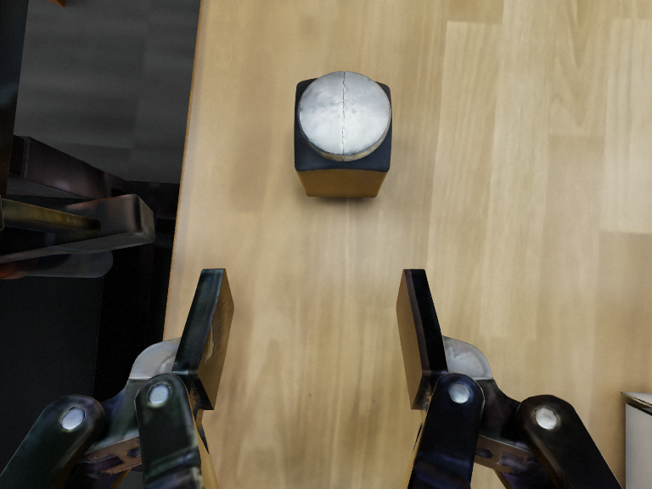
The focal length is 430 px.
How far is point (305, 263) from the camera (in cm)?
20.7
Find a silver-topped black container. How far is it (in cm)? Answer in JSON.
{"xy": [325, 137], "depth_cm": 14.1}
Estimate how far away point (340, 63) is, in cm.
21.2
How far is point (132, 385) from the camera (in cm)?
10.9
